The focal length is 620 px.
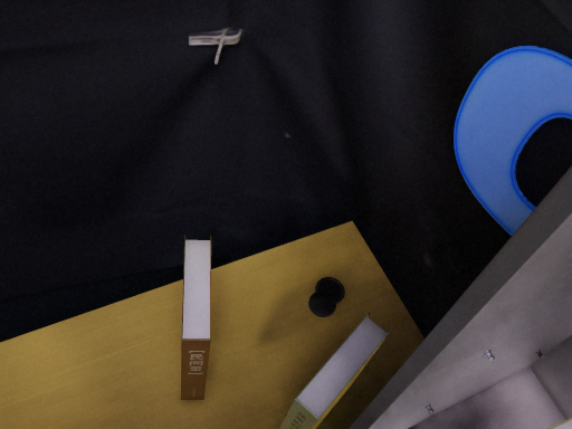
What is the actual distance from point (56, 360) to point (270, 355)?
1.242ft

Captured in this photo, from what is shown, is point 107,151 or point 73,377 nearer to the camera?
point 73,377

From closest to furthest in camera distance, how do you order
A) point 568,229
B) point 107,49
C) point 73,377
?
point 568,229, point 73,377, point 107,49

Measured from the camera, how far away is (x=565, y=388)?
792 mm

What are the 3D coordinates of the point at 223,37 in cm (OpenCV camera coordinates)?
(-12.6, -36.1, 127.0)

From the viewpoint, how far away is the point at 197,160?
1677 mm

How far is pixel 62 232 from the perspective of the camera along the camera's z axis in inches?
68.28

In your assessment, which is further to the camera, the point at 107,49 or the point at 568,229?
the point at 107,49

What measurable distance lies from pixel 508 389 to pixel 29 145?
1106 millimetres

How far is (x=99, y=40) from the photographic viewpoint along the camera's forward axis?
3.920ft

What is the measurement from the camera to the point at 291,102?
138.7 centimetres

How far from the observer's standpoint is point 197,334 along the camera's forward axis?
87.1 cm

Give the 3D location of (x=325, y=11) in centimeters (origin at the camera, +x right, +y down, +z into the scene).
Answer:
(7.2, -37.1, 113.8)

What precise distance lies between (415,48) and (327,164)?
429 mm

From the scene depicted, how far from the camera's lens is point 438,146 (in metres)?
1.079

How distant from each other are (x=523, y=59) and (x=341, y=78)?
0.433 m

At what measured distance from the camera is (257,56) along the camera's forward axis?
135.0 cm

